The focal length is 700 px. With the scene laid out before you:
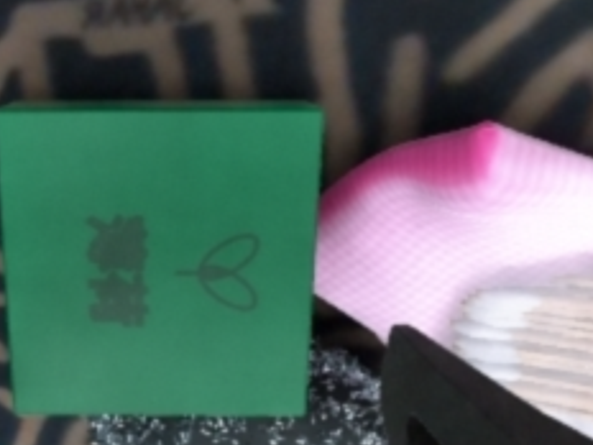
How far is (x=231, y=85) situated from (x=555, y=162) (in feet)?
0.193

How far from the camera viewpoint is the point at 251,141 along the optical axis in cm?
12.5

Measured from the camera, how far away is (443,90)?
0.484ft

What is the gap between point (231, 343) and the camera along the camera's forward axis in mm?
134

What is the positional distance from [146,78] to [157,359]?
0.055 metres

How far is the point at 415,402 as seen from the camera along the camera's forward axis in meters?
0.106

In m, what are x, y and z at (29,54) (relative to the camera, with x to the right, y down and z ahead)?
(-0.052, -0.032, 0.130)

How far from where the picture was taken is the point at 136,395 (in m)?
0.133

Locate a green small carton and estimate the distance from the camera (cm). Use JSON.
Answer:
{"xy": [190, 280], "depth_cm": 12.9}

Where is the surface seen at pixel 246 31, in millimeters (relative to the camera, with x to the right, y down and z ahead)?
(-10, -36, 135)

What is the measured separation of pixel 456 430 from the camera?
0.306 ft

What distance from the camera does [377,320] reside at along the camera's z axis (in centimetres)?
16.2

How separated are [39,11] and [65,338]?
6.2cm

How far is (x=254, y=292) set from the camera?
0.132m
